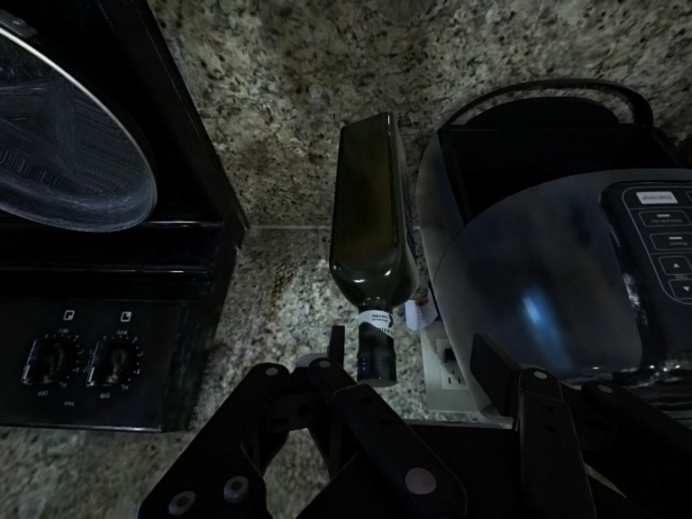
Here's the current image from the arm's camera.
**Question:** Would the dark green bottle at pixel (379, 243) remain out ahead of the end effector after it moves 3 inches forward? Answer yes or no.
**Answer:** Yes

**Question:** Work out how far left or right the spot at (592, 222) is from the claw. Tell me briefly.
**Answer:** Approximately 5.4 inches to the right.

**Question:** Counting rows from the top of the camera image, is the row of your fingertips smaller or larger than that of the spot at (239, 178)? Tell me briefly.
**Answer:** The row number is larger for the fingertips.

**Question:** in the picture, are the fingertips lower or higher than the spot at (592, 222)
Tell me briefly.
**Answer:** The fingertips are lower in the picture.

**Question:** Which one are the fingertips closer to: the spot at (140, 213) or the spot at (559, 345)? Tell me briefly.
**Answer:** The spot at (559, 345) is nearest.

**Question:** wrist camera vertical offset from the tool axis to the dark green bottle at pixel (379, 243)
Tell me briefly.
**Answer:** That's 1.4 inches up, gripper frame.

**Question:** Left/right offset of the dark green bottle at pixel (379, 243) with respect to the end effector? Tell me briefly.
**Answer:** Probably 0.2 inches to the left.

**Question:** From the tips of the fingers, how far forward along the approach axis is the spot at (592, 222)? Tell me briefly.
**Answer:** Something like 2.6 inches.

